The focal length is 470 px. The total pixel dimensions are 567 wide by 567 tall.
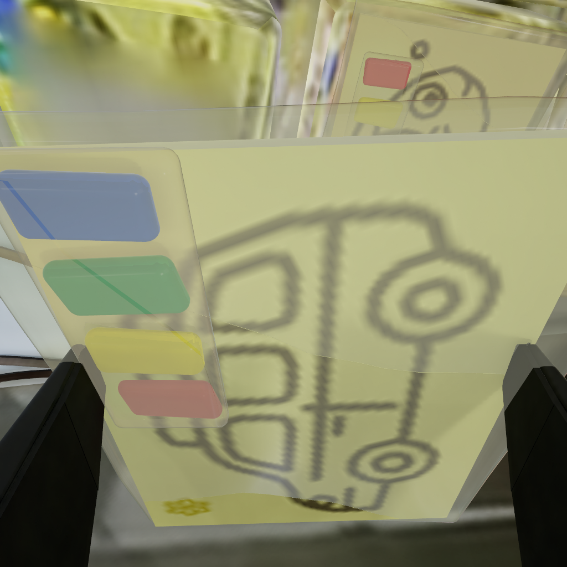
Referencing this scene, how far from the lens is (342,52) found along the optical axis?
18.8cm

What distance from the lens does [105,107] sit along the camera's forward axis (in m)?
0.185

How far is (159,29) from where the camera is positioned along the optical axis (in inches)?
6.53

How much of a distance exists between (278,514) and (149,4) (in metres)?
0.170

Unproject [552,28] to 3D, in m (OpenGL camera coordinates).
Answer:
(0.106, 0.100, -0.187)

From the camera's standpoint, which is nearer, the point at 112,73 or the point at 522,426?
the point at 522,426

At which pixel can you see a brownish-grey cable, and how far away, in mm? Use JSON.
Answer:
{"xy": [41, 361], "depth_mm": 409}

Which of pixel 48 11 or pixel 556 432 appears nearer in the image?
pixel 556 432

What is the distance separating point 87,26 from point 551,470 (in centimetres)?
18.5

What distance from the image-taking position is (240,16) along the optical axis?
0.553ft

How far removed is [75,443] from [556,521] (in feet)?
0.258

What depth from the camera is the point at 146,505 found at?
12.9 cm

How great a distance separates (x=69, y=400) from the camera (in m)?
0.076

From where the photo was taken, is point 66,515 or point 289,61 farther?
point 289,61

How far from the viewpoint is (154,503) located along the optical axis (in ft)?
0.420

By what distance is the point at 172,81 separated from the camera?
179mm

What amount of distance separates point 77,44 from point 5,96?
1.50 inches

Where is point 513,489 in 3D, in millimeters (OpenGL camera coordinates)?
(43, -38, -88)
